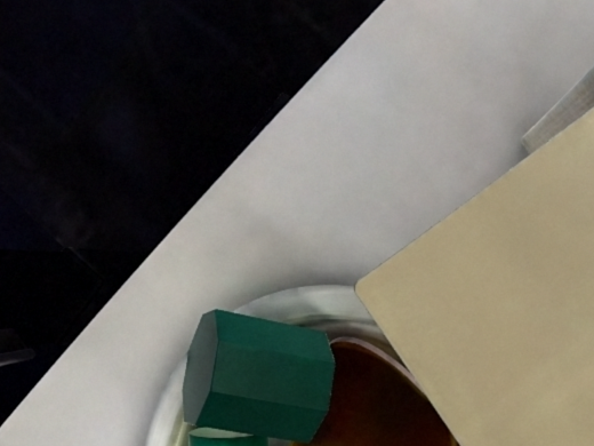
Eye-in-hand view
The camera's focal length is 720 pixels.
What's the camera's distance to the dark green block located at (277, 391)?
21.8 centimeters
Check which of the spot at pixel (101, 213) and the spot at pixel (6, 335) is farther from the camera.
The spot at pixel (101, 213)
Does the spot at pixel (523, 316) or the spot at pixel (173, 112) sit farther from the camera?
The spot at pixel (173, 112)
